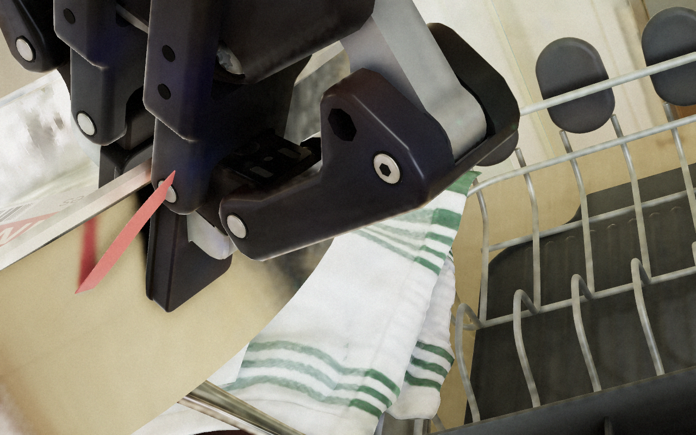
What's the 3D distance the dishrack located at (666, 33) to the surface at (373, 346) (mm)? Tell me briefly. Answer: Straight line: 274 millimeters.
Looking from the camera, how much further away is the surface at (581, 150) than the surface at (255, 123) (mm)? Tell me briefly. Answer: Just about 479 millimeters.
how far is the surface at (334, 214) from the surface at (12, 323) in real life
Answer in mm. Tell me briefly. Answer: Roughly 87 millimeters.
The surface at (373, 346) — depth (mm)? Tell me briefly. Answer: Depth: 555 millimeters.
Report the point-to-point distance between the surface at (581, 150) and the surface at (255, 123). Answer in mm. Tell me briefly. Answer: About 503 millimeters apart.
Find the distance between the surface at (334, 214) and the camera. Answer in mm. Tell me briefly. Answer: The surface at (334, 214) sits about 210 millimeters away.
